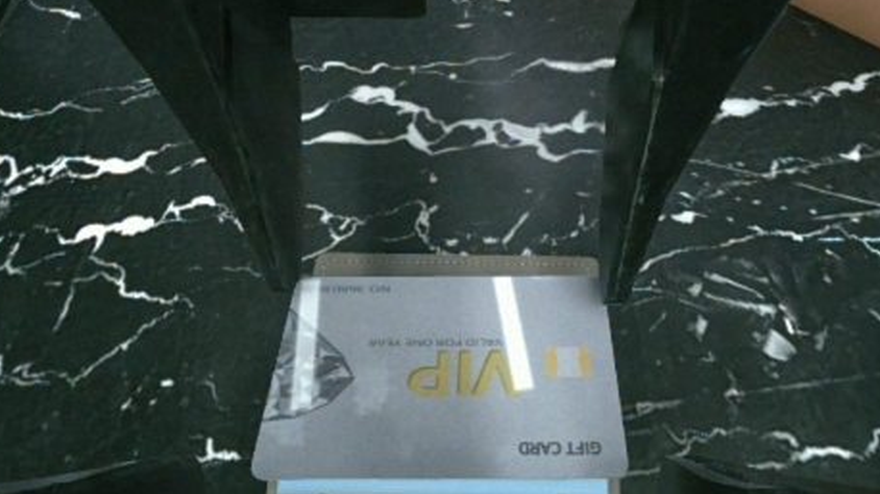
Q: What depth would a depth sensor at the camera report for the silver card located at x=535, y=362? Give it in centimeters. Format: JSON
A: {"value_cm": 16.1}
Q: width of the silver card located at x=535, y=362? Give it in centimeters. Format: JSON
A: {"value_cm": 5.3}
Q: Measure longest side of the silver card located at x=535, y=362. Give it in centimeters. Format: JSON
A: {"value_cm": 8.5}
